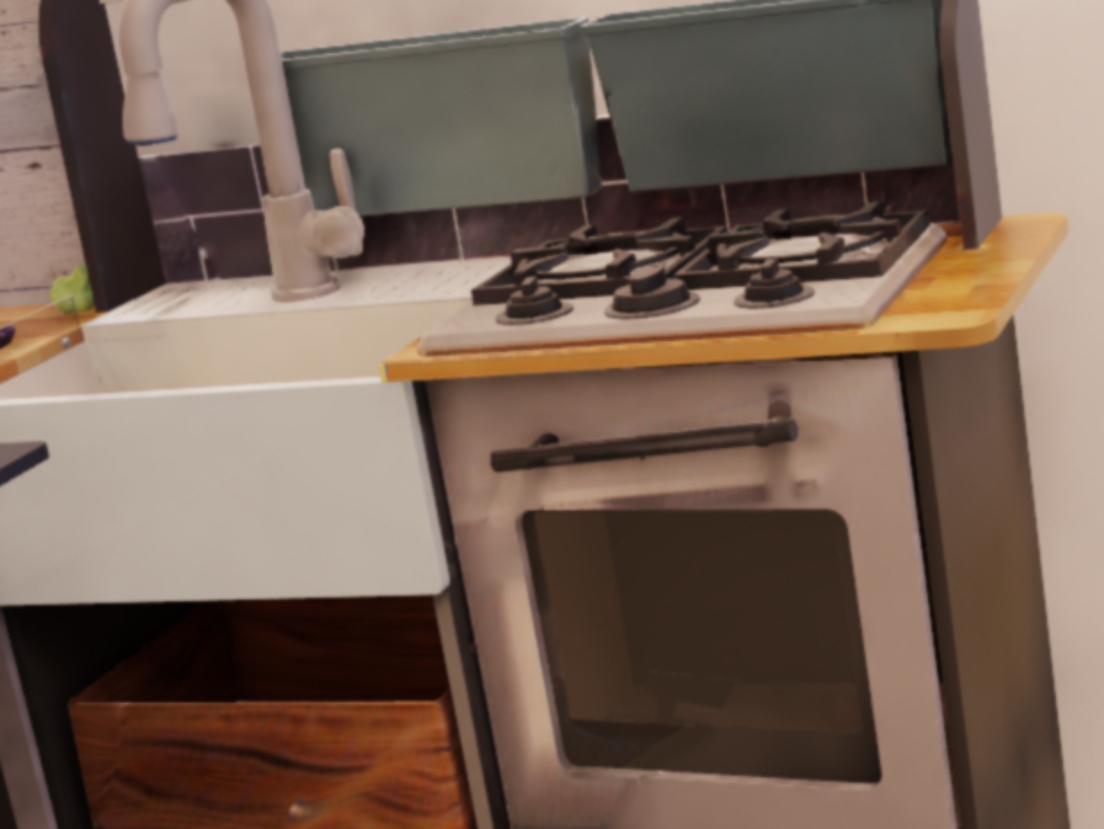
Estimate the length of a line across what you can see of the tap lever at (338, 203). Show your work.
Real size ≈ 7.8 cm
Endpoints: (338, 149), (338, 257)
Size in the image = 257 − 149 = 108 px
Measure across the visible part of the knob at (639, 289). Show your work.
Real size ≈ 4.5 cm
Endpoints: (613, 295), (684, 281)
Size in the image = √((684 − 613)² + (295 − 281)²) = 72 px
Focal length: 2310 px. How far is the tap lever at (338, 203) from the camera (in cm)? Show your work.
Distance from the camera = focal length × real size ÷ size in the image = 2310 × 7.8 ÷ 108 = 166.8 cm
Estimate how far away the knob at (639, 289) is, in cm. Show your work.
Distance from the camera = focal length × real size ÷ size in the image = 2310 × 4.5 ÷ 72 = 144.4 cm
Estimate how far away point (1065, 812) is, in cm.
169.5
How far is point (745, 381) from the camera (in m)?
1.38
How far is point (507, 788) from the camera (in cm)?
155.3
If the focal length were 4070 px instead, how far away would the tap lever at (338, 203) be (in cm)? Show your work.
Distance from the camera = focal length × real size ÷ size in the image = 4070 × 7.8 ÷ 108 = 293.9 cm
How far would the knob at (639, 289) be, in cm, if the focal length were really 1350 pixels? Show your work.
Distance from the camera = focal length × real size ÷ size in the image = 1350 × 4.5 ÷ 72 = 84.4 cm
